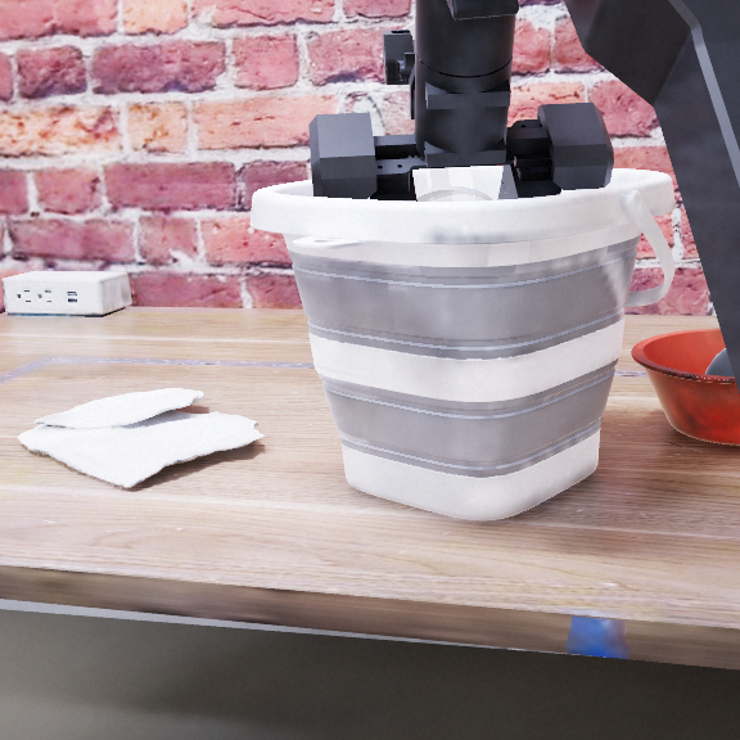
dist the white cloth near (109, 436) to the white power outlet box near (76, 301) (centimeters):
55.3
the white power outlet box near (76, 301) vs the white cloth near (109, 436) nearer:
white cloth
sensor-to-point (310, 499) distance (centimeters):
73.2
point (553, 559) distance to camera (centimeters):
61.5
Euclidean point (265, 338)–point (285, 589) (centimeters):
63.4
